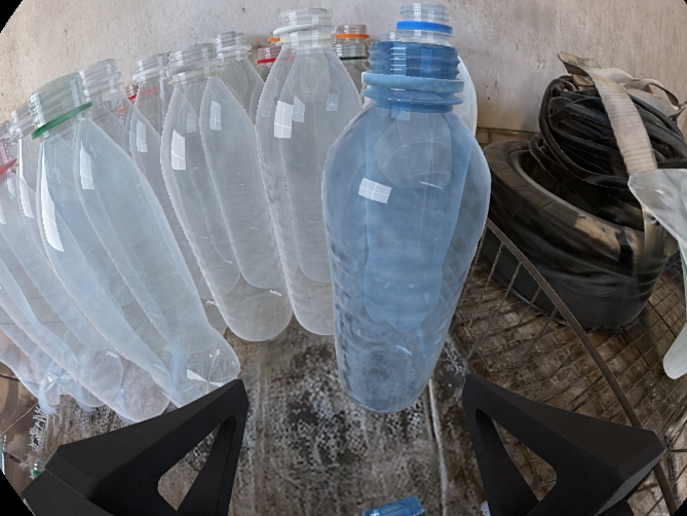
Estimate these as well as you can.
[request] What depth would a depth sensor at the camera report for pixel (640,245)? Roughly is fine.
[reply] 15 centimetres
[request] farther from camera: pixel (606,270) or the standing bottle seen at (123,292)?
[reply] pixel (606,270)
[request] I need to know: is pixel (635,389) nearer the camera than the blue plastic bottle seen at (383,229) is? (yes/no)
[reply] no
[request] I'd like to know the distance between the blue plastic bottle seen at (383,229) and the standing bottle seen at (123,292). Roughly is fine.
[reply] 10 centimetres
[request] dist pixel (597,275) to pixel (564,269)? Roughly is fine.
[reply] 3 centimetres
